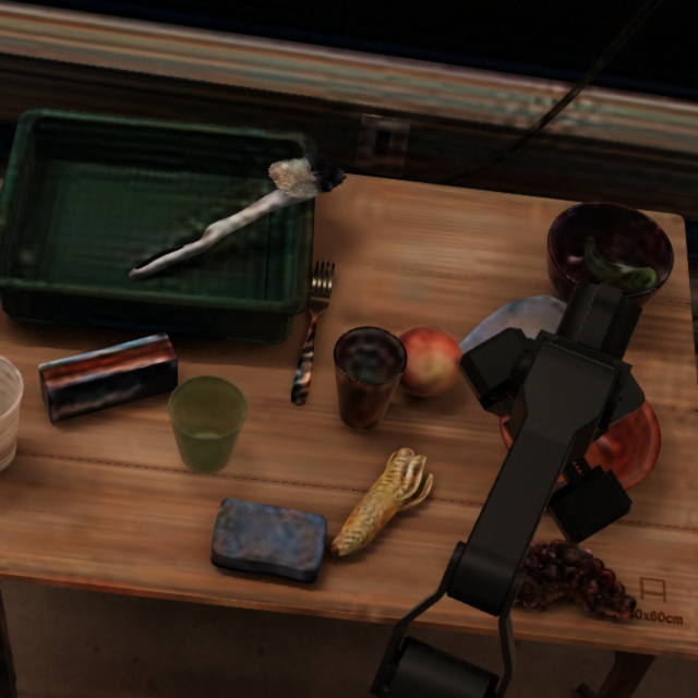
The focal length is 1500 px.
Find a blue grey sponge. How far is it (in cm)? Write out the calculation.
Position in the image: (269, 533)
Opposite edges: (213, 531), (323, 550)
Size in the image = √((323 - 213)² + (550 - 531)²) = 112 px
Real size ≈ 10.9 cm
Depth = focal length · real size / size in the image = 1500 · 10.9 / 112 = 146.0 cm
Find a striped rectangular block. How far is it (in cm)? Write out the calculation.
Position in the image: (93, 375)
Opposite edges: (41, 395), (177, 360)
Size in the image = √((177 - 41)² + (395 - 360)²) = 140 px
Real size ≈ 14.2 cm
Depth = focal length · real size / size in the image = 1500 · 14.2 / 140 = 152.1 cm
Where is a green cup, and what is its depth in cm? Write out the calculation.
Position in the image: (200, 440)
Opposite edges: (187, 467), (218, 376)
Size in the image = √((218 - 187)² + (467 - 376)²) = 96 px
Real size ≈ 10.0 cm
Depth = focal length · real size / size in the image = 1500 · 10.0 / 96 = 156.2 cm
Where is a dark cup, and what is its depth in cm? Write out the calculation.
Position in the image: (365, 348)
Opposite edges: (370, 326), (370, 428)
Size in the image = 428 - 326 = 102 px
Real size ≈ 11.2 cm
Depth = focal length · real size / size in the image = 1500 · 11.2 / 102 = 164.7 cm
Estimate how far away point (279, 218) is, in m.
1.741
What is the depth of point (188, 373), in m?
1.609
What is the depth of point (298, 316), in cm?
167.1
